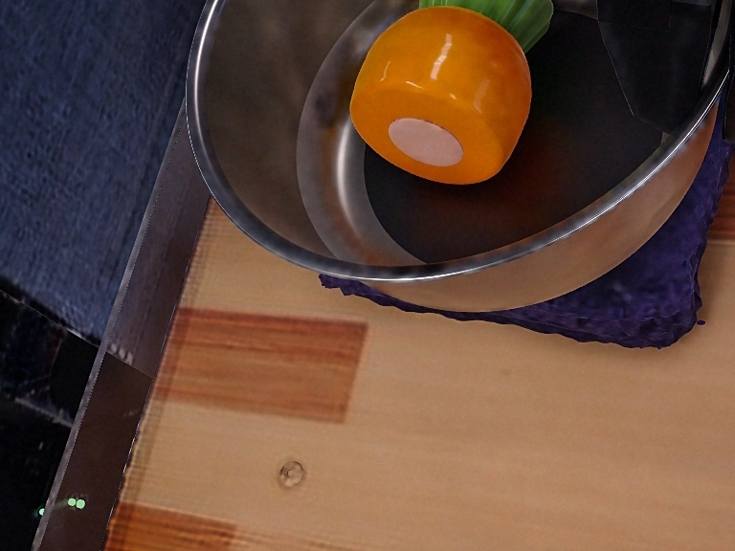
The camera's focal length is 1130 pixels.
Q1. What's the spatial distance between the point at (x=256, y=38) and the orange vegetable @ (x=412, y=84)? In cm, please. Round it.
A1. about 5 cm

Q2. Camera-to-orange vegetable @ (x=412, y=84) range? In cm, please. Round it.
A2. about 23 cm

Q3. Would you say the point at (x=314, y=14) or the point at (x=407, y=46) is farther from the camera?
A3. the point at (x=314, y=14)

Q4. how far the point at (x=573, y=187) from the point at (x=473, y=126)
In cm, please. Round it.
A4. about 3 cm

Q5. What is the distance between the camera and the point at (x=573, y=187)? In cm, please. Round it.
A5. about 25 cm

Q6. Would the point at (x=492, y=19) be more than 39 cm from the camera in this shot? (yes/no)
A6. no

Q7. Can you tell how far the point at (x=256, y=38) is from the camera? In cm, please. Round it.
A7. about 26 cm

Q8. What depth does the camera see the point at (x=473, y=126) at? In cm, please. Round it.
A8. about 23 cm

